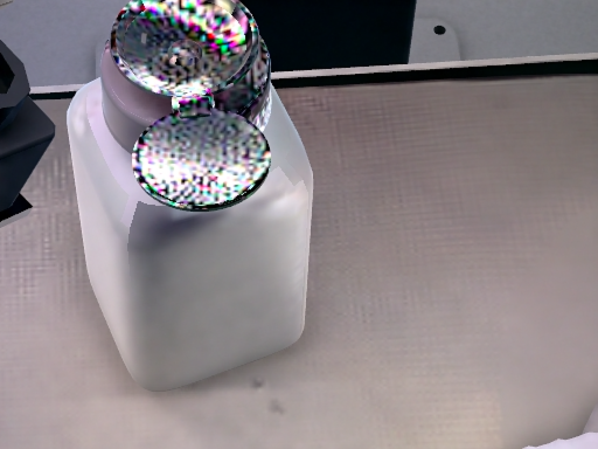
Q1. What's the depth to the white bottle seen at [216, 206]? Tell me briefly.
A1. Around 40.0 cm.

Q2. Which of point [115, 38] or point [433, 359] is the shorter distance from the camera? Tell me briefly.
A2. Point [115, 38].

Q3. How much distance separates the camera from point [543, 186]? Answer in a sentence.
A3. The depth is 56.8 cm.

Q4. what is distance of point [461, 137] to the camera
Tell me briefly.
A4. Close to 57.8 cm.

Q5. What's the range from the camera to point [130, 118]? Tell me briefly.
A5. About 43.3 cm from the camera.

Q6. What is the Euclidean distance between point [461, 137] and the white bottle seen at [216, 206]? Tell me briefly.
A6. Close to 19.5 cm.

